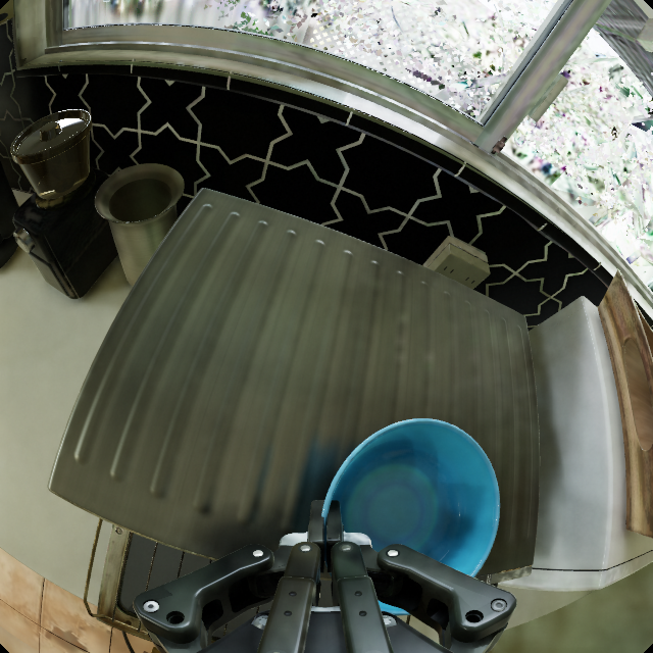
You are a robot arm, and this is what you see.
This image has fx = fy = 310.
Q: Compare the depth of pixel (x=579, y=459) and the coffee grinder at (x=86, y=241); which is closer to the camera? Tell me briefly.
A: pixel (x=579, y=459)
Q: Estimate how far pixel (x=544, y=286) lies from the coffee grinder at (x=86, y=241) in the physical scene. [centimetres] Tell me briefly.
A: About 77.0 cm apart.
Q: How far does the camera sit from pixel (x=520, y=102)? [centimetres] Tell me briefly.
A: Depth: 28.2 cm.
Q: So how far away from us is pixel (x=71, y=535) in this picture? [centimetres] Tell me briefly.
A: Approximately 26.6 cm.
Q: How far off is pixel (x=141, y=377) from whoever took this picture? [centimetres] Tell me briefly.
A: Pixel (x=141, y=377) sits about 18.5 cm away.
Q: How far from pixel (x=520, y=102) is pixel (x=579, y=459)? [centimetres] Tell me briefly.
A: approx 46.1 cm
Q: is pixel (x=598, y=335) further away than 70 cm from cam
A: No.
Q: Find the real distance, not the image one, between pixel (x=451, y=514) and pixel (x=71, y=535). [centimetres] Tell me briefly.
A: Close to 48.0 cm.
